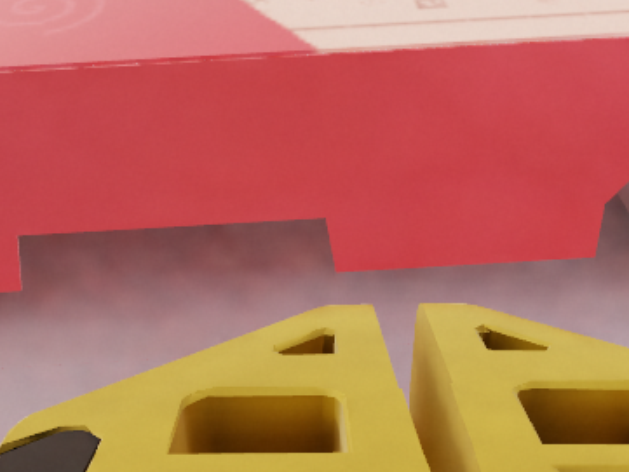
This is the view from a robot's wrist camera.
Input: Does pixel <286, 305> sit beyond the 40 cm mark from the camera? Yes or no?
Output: no
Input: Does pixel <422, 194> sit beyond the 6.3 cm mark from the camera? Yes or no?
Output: yes
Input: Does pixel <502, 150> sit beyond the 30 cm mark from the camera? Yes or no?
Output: no
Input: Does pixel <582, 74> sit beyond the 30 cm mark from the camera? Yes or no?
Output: no
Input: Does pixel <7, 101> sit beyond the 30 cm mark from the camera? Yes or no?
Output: no
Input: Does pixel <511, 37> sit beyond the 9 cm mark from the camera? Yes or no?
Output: yes
